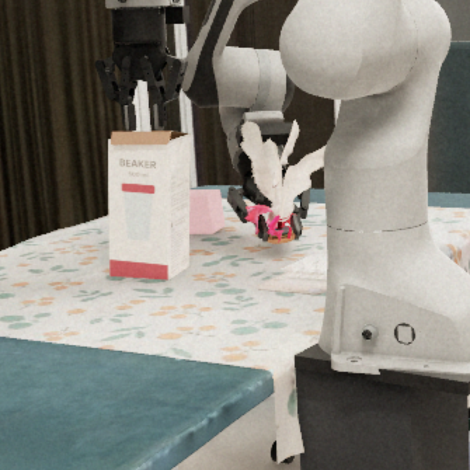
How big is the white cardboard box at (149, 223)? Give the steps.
Physical span ≈ 21.1 cm
Endpoints: (149, 131), (149, 279)
Apparent span = 279 − 131 = 148 px
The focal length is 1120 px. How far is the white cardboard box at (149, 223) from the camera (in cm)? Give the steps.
Depth = focal length × physical span / apparent span = 1120 × 21.1 / 148 = 159.7 cm
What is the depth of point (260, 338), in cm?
130.2
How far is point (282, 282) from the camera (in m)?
1.54
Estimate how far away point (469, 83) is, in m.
2.69
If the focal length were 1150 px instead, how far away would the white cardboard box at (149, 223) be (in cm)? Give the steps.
Depth = focal length × physical span / apparent span = 1150 × 21.1 / 148 = 164.0 cm
